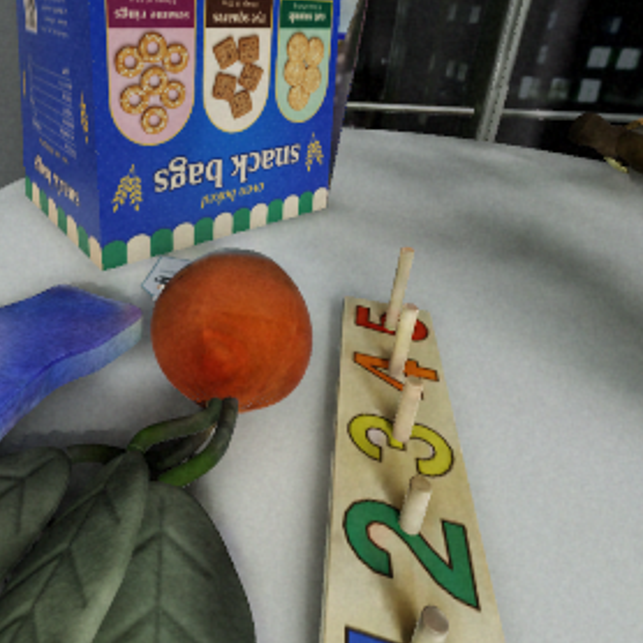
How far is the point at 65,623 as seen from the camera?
142 millimetres

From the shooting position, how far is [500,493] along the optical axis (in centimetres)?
25.1

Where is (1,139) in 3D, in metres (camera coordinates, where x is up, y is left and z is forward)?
(0.374, 0.667, 0.828)

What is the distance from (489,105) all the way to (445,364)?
5.984 feet

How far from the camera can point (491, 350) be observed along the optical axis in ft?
1.10

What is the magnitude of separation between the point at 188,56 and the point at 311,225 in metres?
0.20

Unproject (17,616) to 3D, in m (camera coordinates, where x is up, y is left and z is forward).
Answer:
(-0.081, 0.091, 0.150)

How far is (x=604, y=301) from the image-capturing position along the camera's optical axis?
0.41 metres

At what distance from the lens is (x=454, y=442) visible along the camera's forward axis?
0.25 meters

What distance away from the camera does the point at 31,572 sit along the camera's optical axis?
162 millimetres

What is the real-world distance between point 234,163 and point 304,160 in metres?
0.08

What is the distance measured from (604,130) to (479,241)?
362 millimetres

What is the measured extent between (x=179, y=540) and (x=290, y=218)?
1.053 feet

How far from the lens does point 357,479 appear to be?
0.22 meters

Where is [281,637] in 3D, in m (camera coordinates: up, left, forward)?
(-0.091, 0.019, 0.184)

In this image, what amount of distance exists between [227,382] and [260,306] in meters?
0.03

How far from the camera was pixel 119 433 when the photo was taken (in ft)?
0.74

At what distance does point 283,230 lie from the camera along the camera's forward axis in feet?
1.40
